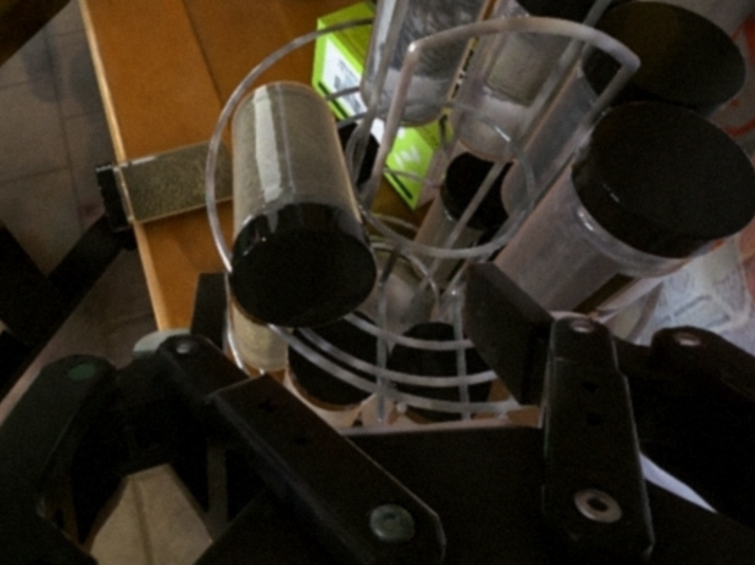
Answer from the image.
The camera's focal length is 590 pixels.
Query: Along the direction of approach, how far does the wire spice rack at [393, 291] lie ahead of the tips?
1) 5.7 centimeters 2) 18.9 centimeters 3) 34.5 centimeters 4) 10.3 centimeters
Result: 2) 18.9 centimeters
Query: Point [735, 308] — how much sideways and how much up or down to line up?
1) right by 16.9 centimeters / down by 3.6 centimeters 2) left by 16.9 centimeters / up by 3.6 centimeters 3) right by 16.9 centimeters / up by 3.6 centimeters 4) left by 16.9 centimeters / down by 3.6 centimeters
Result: 1) right by 16.9 centimeters / down by 3.6 centimeters
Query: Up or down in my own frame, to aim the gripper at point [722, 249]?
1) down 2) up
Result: 1) down
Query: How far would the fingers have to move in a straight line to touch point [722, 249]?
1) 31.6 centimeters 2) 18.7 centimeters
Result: 2) 18.7 centimeters
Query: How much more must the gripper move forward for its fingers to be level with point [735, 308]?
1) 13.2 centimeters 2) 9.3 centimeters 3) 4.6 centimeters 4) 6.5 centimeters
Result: 3) 4.6 centimeters
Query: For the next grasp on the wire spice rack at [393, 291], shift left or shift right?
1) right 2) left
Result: 1) right
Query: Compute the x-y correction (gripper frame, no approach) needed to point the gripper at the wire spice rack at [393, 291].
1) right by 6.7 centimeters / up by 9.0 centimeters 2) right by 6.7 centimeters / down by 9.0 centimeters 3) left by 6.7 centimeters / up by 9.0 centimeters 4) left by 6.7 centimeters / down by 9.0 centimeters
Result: 2) right by 6.7 centimeters / down by 9.0 centimeters
